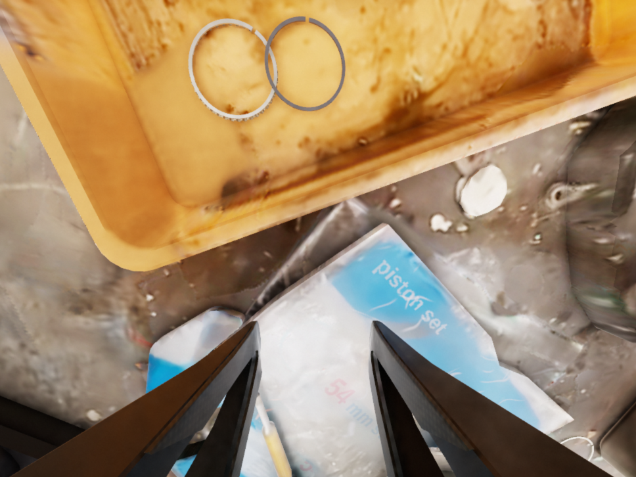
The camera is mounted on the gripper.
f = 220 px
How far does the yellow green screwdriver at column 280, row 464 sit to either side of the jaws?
Left: 3.0 centimeters
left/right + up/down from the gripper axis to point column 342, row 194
Right: 1.6 centimeters; up: 5.2 centimeters
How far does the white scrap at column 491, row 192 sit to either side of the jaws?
Right: 13.5 centimeters
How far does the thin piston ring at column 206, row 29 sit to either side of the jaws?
Left: 6.5 centimeters
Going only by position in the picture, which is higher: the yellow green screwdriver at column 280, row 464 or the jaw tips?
The jaw tips
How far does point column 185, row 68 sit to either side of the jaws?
Left: 8.1 centimeters
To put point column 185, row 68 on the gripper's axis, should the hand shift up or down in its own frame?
Up
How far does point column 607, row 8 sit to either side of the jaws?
Right: 19.8 centimeters
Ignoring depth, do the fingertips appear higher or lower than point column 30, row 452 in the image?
Higher
